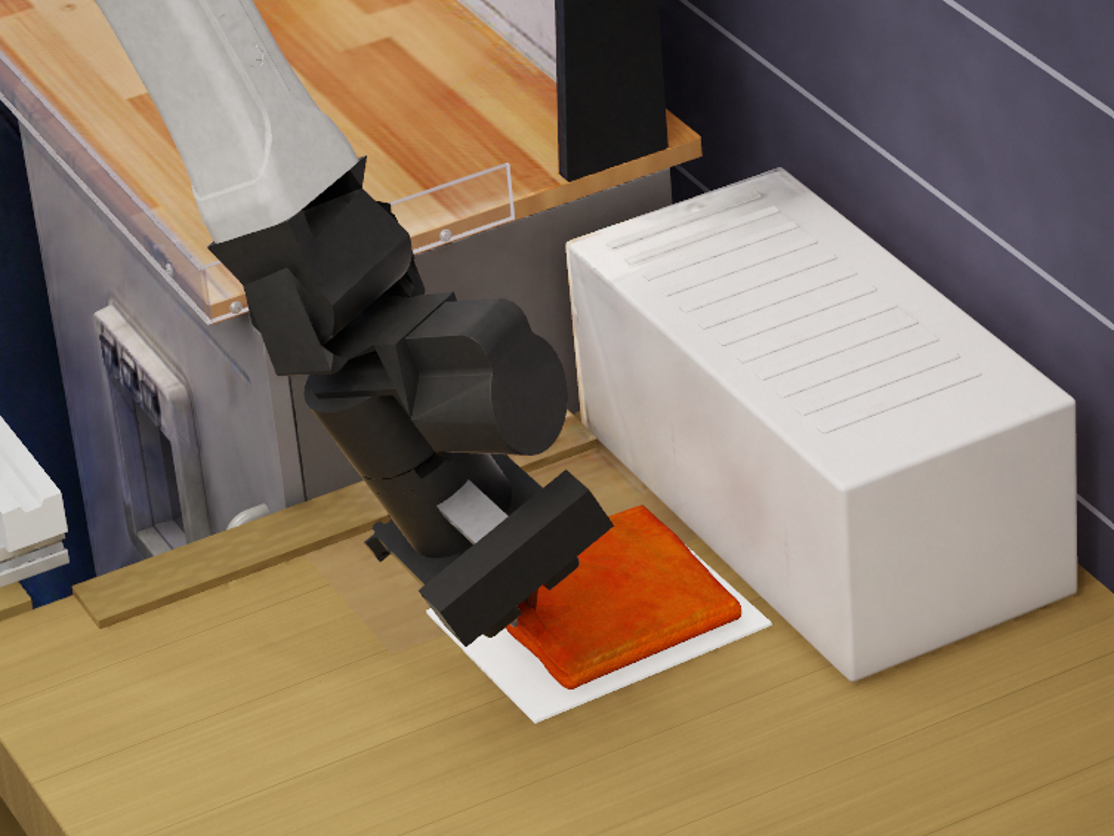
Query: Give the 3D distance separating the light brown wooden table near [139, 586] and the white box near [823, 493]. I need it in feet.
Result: 1.3
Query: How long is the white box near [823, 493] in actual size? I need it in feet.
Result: 1.0
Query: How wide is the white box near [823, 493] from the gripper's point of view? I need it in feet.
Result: 0.6
